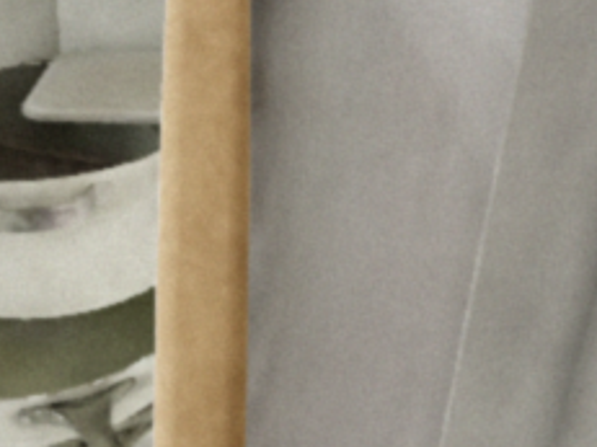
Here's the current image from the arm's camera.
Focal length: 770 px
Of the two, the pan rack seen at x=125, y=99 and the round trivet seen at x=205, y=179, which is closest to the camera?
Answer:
Of the two, the pan rack seen at x=125, y=99 and the round trivet seen at x=205, y=179, the one nearest the camera is the round trivet.
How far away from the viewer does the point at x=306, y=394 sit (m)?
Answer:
The point at x=306, y=394 sits 0.13 metres from the camera.
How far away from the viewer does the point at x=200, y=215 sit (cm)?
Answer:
From the viewpoint of this photo, the point at x=200, y=215 is 7 centimetres away.
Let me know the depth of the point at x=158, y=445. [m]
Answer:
The point at x=158, y=445 is at a depth of 0.07 metres.
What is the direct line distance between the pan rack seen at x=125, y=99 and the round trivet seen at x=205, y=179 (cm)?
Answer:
A string stretched from the pan rack seen at x=125, y=99 to the round trivet seen at x=205, y=179 would measure 54 centimetres.
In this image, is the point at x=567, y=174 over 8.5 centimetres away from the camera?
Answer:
yes
